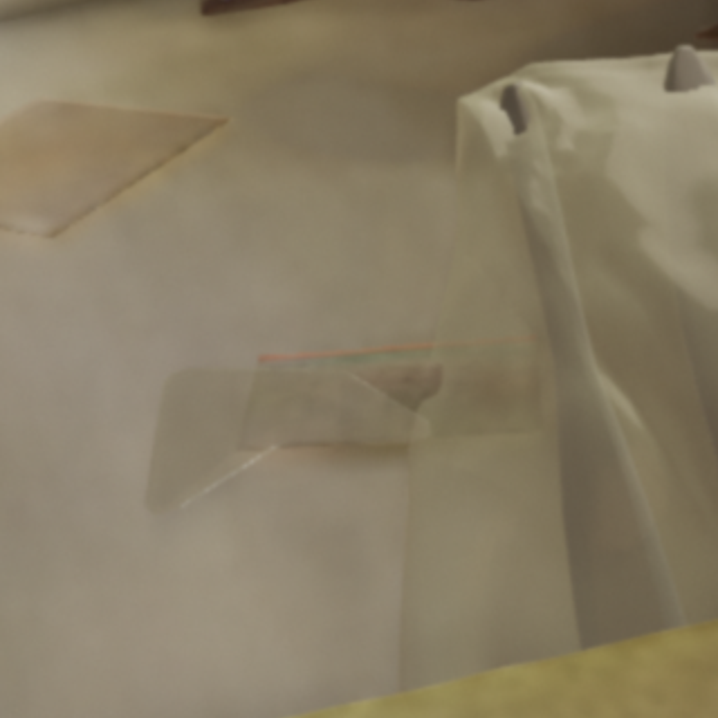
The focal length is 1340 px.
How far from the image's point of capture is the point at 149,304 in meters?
0.171

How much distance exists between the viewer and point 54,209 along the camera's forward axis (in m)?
0.198

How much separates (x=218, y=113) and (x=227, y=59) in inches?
1.07

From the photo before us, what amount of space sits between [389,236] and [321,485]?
5.5cm

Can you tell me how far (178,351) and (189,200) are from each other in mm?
44

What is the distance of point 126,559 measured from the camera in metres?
0.127

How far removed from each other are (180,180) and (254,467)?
79 mm

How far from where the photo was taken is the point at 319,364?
14.9 cm

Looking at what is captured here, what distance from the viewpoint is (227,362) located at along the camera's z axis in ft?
0.511

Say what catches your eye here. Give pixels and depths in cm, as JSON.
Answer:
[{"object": "flat square", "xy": [75, 173], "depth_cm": 20.8}, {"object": "white package", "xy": [645, 337], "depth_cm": 12.9}]

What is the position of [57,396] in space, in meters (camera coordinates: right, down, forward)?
(-0.034, 0.004, 0.154)

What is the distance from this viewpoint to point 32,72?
25.8 centimetres

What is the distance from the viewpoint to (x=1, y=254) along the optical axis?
0.621ft

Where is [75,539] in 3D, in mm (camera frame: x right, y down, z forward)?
(-28, 18, 130)

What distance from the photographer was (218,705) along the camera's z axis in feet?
0.355
